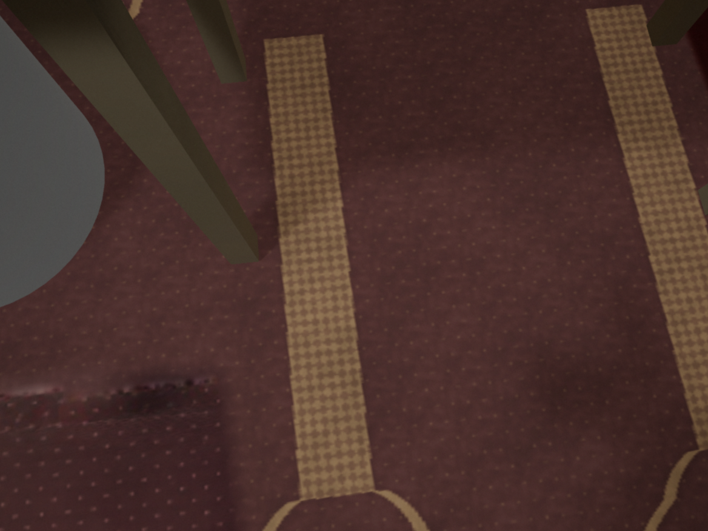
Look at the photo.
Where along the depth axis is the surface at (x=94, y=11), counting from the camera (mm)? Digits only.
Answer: 338
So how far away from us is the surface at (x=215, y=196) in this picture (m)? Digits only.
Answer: 0.617
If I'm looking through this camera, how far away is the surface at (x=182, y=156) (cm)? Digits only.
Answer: 52.1
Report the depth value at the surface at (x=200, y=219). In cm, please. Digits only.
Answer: 68.1
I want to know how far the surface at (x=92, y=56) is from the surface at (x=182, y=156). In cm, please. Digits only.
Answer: 15.2
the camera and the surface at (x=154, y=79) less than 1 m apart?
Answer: yes
